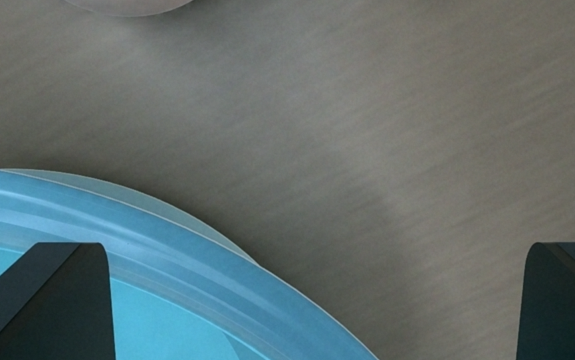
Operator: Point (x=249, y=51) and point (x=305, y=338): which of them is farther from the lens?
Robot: point (x=249, y=51)
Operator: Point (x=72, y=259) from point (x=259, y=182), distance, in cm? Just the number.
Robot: 14.2
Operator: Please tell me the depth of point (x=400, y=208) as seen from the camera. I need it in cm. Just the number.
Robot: 21.7
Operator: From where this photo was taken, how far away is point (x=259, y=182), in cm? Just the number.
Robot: 21.3
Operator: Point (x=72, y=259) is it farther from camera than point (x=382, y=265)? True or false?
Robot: false
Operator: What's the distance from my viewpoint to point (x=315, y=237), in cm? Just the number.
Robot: 22.0
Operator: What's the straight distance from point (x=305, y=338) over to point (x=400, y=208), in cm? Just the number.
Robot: 9.6
